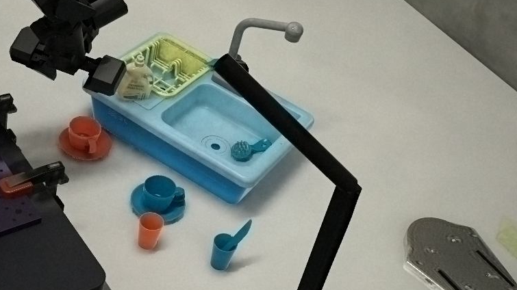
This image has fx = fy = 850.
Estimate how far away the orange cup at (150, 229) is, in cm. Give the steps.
Actual size ≈ 6.2 cm
Edges: (148, 249), (152, 212)
Size in the image = sqrt((152 - 148)^2 + (249 - 212)^2) = 37 px
Depth = focal length * actual size / size in the image = 850 * 6.2 / 37 = 142.4 cm
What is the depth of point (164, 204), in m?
1.491
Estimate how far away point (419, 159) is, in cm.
182.3
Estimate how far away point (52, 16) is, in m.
1.254
